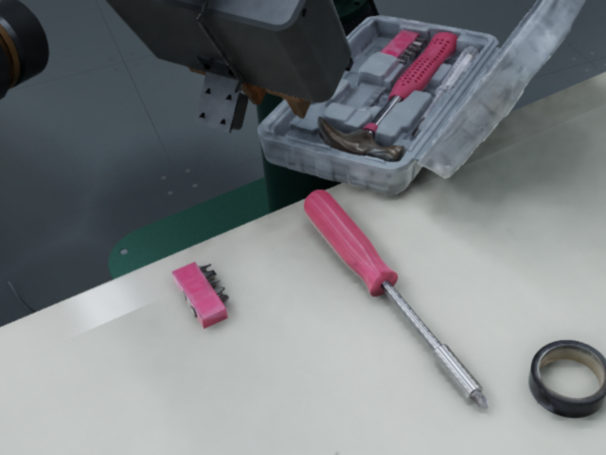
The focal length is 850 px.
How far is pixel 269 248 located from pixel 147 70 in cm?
161.0

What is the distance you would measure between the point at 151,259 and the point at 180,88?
2.770 ft

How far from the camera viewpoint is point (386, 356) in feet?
1.595

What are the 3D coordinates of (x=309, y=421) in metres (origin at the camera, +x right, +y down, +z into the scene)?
(0.003, 0.104, 0.458)

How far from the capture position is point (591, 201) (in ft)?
1.870

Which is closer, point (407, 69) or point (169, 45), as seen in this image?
point (169, 45)

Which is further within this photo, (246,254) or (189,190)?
(189,190)

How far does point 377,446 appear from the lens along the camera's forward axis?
0.445 metres

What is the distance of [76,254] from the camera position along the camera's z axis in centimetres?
162.6

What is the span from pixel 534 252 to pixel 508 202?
48 millimetres

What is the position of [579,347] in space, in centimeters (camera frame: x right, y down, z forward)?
(15.1, 6.6, 46.8)

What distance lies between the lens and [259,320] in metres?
0.511

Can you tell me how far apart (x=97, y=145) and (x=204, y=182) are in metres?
0.285

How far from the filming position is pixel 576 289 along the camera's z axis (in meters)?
0.515

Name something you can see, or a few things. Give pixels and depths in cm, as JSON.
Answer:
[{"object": "pink screwdriver", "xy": [356, 244], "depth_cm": 52.2}, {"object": "black tape roll", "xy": [556, 408], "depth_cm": 44.9}]

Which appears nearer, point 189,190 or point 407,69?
point 407,69

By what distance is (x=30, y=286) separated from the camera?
1571mm

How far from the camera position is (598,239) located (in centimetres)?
54.4
